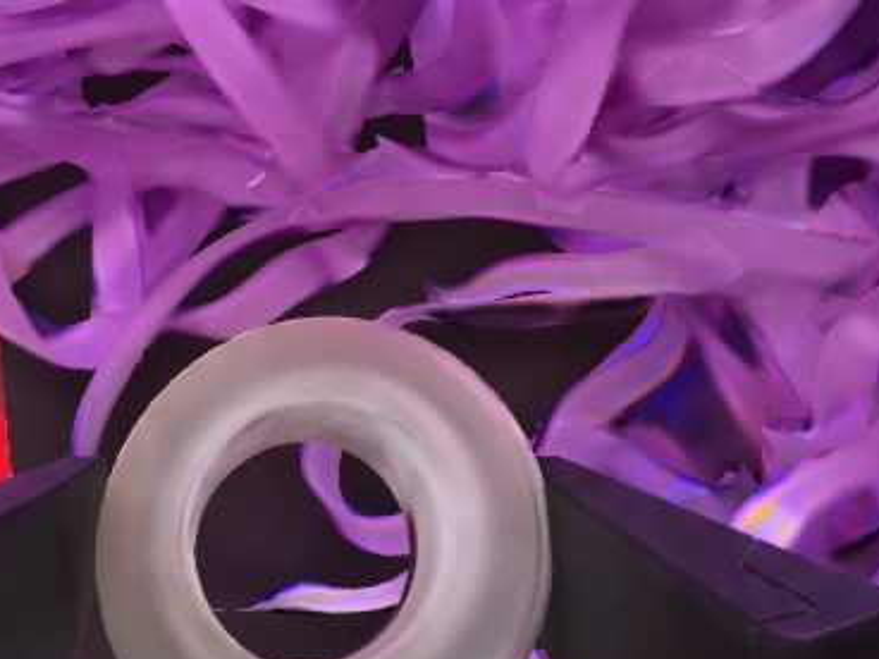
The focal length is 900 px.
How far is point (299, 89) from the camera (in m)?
0.15
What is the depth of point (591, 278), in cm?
15.1
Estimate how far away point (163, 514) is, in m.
0.10
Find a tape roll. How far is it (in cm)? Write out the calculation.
Location: (412, 445)
Endpoints: (103, 502), (546, 502)
Span in pixels = 546 - 103 = 443 px
Physical span ≈ 4.7 cm
Depth = focal length * physical span / span in pixels = 900 * 4.7 / 443 = 9.5 cm
